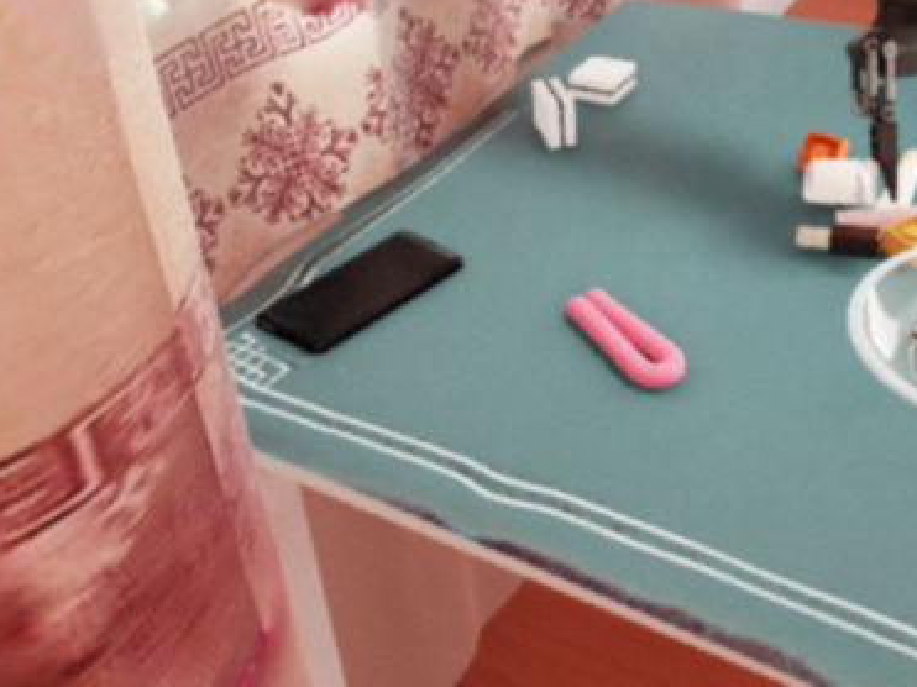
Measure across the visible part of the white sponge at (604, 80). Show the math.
True size ~ 6.7 cm
Opposite edges: (569, 80), (634, 80)
Size in pixels = 634 - 569 = 65 px
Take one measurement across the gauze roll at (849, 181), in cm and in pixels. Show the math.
True size ~ 6.1 cm
Opposite edges: (803, 181), (876, 181)
Size in pixels = 876 - 803 = 73 px
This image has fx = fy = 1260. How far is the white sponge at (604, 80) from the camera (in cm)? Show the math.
Depth = focal length * true size / size in pixels = 1260 * 6.7 / 65 = 129.9 cm
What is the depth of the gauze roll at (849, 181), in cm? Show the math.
Depth = focal length * true size / size in pixels = 1260 * 6.1 / 73 = 105.3 cm
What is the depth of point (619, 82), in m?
1.255
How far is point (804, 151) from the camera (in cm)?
109.6
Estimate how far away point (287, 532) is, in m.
1.046
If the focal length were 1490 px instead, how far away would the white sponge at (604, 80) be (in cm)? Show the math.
Depth = focal length * true size / size in pixels = 1490 * 6.7 / 65 = 153.6 cm
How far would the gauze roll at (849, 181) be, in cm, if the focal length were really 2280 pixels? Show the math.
Depth = focal length * true size / size in pixels = 2280 * 6.1 / 73 = 190.5 cm
